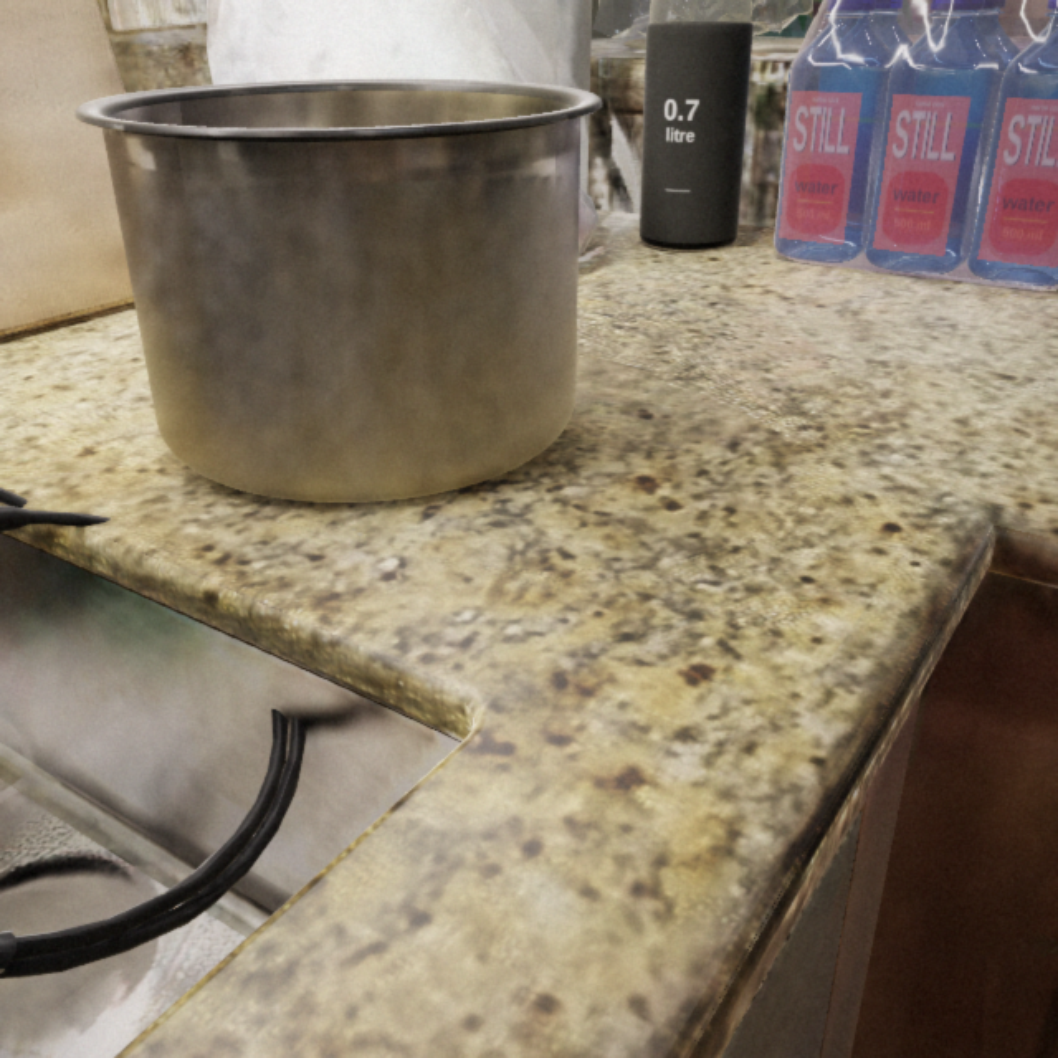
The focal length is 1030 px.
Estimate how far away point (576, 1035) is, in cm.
19.1
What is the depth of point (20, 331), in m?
0.61
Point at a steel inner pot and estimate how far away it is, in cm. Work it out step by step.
Location: (333, 343)
Opposite edges: (132, 295), (578, 286)
Apparent size = √((578 − 132)² + (295 − 286)²) = 446 px
True size ≈ 16.7 cm
Depth = focal length × true size / apparent size = 1030 × 16.7 / 446 = 38.6 cm
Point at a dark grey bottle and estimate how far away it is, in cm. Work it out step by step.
Location: (698, 172)
Opposite edges: (643, 122), (745, 125)
Apparent size = √((745 − 643)² + (125 − 122)²) = 102 px
True size ≈ 7.3 cm
Depth = focal length × true size / apparent size = 1030 × 7.3 / 102 = 73.7 cm
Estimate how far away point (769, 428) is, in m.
0.46
